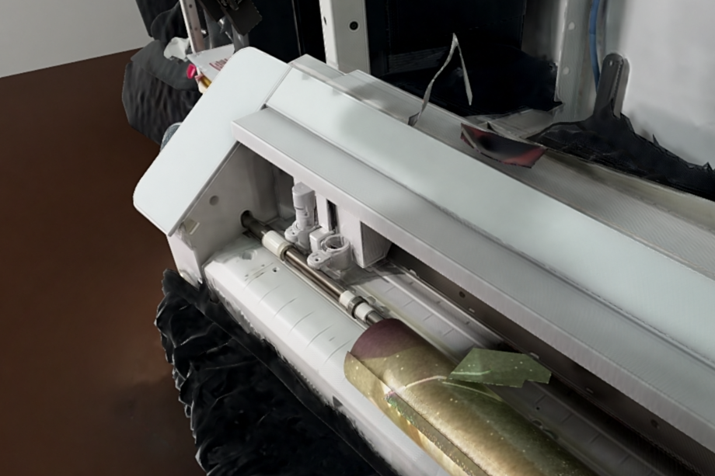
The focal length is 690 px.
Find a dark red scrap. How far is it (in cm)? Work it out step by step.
Location: (483, 143)
Endpoints: (460, 136), (538, 159)
Span in the image = sqrt((538 - 460)^2 + (159 - 136)^2) = 81 px
Real span ≈ 5.3 cm
Depth = focal length * real span / span in the image = 690 * 5.3 / 81 = 45.1 cm
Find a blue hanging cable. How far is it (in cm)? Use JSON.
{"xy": [594, 55], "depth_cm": 76.9}
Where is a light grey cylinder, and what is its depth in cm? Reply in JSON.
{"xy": [306, 196], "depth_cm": 51.2}
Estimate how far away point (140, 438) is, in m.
1.48
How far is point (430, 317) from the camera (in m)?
0.49
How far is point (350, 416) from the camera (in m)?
0.45
